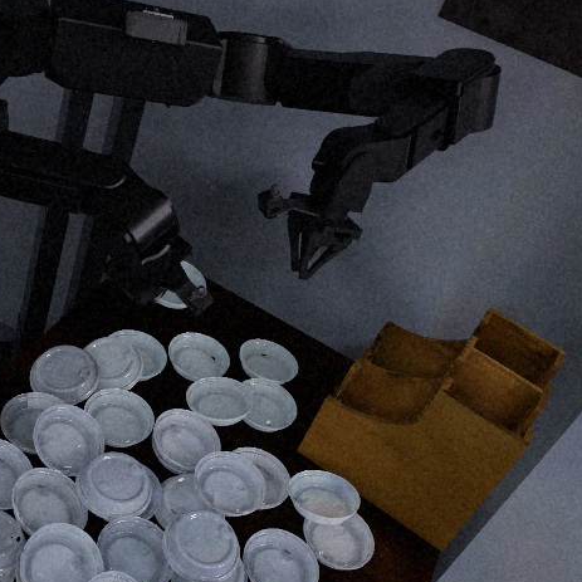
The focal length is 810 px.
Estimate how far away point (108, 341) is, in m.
1.104
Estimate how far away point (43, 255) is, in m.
1.638
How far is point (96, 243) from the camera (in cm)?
164.8
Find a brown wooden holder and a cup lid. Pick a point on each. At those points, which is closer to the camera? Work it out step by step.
Brown wooden holder: at (443, 463), depth ≈ 98.4 cm
Cup lid: at (228, 407), depth ≈ 109.1 cm
Depths: 98.4 < 109.1
Answer: brown wooden holder
